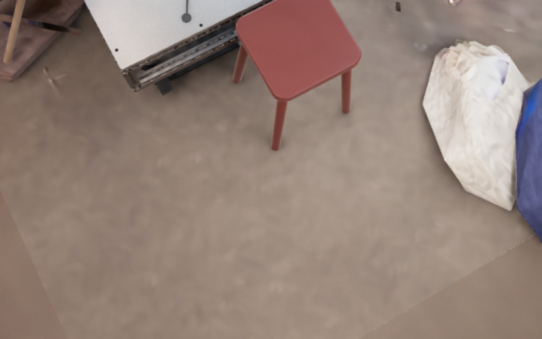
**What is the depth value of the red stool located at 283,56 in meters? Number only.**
1.59

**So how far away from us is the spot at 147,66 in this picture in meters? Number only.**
1.77

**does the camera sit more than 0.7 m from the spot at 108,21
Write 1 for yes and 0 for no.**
1

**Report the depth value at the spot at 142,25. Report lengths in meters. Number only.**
1.63

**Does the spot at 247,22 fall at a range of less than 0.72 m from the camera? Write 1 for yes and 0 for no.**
0

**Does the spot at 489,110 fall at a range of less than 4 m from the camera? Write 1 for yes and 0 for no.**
1

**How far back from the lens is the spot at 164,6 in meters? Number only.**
1.64

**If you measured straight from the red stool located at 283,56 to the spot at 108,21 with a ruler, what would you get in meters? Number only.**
0.51

